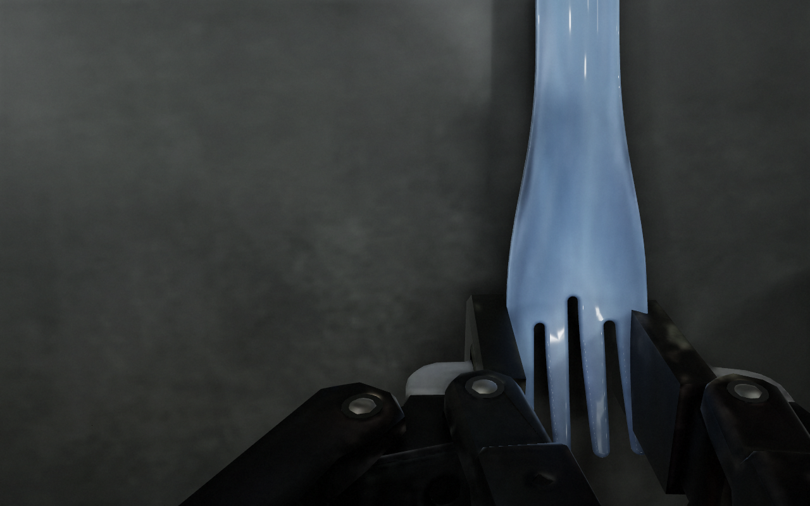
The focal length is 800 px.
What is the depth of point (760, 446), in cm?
10.7
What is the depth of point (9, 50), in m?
0.151
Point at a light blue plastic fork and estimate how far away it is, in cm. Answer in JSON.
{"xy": [574, 175], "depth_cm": 15.2}
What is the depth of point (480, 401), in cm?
11.7
